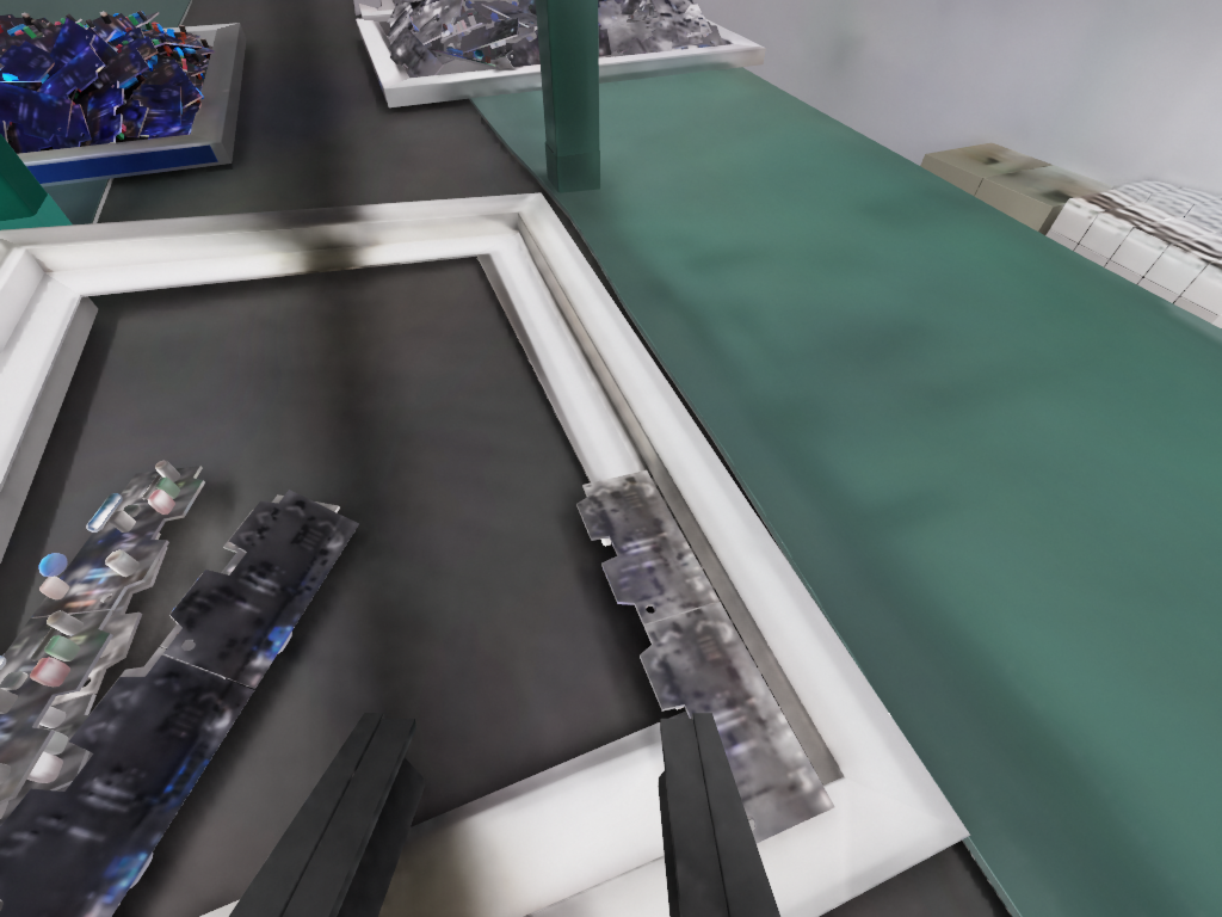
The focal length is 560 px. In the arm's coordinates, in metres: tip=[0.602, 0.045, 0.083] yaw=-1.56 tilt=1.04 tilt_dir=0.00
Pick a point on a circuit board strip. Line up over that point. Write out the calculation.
Circuit board strip: at (134, 527)
Where the gripper would land: (559, 792)
Gap right in the image ≈ -0.194 m
Gap up in the image ≈ 0.101 m
Image right, in the arm's axes = (cos(yaw), sin(yaw)) = (cos(-1.56), sin(-1.56)) = (0.011, -1.000)
Image up, in the arm's axes = (-sin(yaw), cos(yaw)) = (1.000, 0.011)
Move = gap right * image right + gap up * image up = -0.194 * (0.011, -1.000) + 0.101 * (1.000, 0.011) = (0.099, 0.195) m
Goal = tip + move = (0.602, 0.045) + (0.099, 0.195) = (0.701, 0.240) m
Length of the move = sqrt(0.099^2 + 0.195^2) = 0.219 m
Lined up before moving (within 0.02 m)? 0.219 >= 0.02, so no
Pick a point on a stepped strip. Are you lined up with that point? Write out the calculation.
Stepped strip: at (658, 561)
Where the gripper would land: (559, 792)
Gap right in the image ≈ 0.038 m
Gap up in the image ≈ 0.084 m
Image right, in the arm's axes = (cos(yaw), sin(yaw)) = (cos(-1.56), sin(-1.56)) = (0.011, -1.000)
Image up, in the arm's axes = (-sin(yaw), cos(yaw)) = (1.000, 0.011)
Move = gap right * image right + gap up * image up = 0.038 * (0.011, -1.000) + 0.084 * (1.000, 0.011) = (0.084, -0.037) m
Goal = tip + move = (0.602, 0.045) + (0.084, -0.037) = (0.686, 0.008) m
Length of the move = sqrt(0.084^2 + (-0.037)^2) = 0.092 m
Lined up (within 0.02 m)? 0.092 >= 0.02, so no
